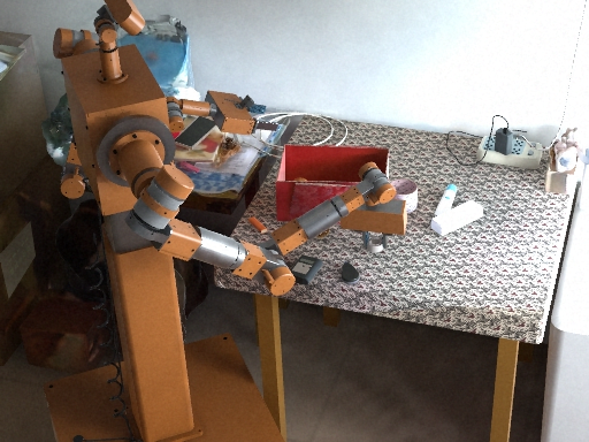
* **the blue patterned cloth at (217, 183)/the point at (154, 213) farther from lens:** The blue patterned cloth at (217, 183)
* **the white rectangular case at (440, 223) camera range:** 2.85m
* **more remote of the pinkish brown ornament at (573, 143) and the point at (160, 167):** The pinkish brown ornament at (573, 143)
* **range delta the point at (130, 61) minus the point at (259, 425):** -0.54m
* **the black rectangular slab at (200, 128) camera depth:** 3.26m
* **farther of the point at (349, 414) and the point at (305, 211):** The point at (349, 414)
